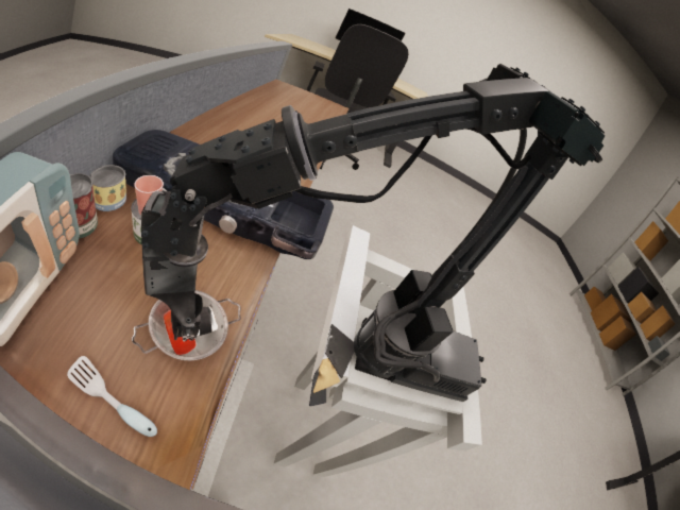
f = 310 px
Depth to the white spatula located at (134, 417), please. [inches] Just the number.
9.9
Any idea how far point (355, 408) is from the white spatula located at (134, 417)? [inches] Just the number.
12.0
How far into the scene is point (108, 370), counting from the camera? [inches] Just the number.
10.9
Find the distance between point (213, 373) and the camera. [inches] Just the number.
13.3
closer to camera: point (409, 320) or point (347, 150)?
point (347, 150)
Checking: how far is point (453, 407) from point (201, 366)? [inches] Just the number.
14.5
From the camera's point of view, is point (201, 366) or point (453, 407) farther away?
point (453, 407)
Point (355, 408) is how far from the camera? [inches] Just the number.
16.8
